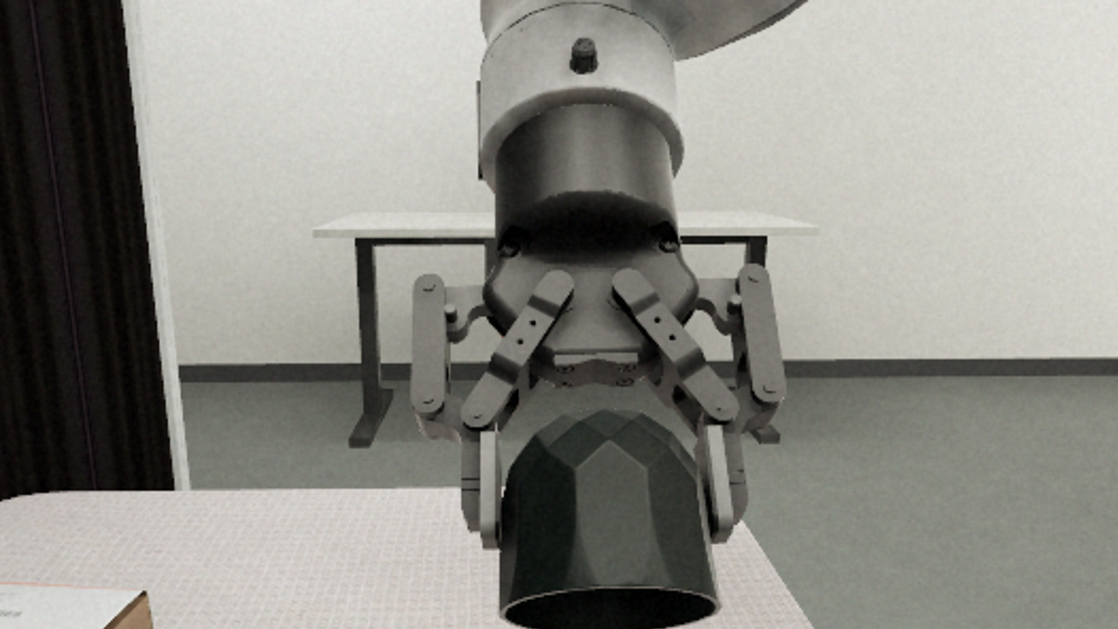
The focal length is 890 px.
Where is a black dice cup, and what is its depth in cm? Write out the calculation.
Location: (568, 557)
Endpoints: (501, 521), (707, 521)
Apparent span = 707 - 501 = 206 px
True span: about 6.9 cm
Distance = focal length * true span / apparent span = 890 * 6.9 / 206 = 29.8 cm
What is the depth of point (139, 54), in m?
1.013
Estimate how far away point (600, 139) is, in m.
0.342
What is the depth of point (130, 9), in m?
0.994
